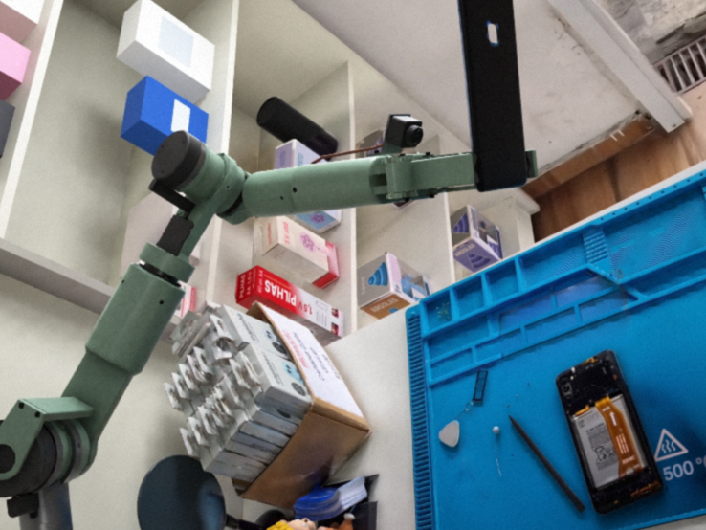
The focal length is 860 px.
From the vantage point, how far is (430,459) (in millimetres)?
1038

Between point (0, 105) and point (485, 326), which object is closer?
point (485, 326)

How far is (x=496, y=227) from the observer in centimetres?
238.6

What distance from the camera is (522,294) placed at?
1.032 metres

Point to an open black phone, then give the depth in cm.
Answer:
(616,434), 87.2 cm

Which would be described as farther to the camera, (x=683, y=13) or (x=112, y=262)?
(x=683, y=13)

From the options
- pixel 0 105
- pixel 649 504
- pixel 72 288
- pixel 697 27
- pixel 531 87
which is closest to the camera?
pixel 649 504

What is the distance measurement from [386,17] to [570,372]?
1252mm

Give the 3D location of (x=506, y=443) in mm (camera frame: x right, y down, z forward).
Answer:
(174, 202, 973)

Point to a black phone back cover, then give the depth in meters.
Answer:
(490,111), 0.663 meters

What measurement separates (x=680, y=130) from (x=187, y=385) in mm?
1656

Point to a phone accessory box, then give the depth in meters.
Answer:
(264, 399), 1.040 meters

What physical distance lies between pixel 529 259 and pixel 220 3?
1.009 metres

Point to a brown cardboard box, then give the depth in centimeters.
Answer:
[324,442], 109.9 centimeters

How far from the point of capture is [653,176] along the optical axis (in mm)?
2261

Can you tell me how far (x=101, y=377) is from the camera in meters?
0.851

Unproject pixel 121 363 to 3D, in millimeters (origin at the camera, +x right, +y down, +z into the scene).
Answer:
(-225, 95, 836)

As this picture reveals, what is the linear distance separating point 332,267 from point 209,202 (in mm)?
829

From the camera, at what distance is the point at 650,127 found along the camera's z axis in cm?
229.7

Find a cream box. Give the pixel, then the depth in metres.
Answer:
(301, 248), 1.628 metres

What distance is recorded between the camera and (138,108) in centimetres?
147.3

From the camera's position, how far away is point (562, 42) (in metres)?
2.050
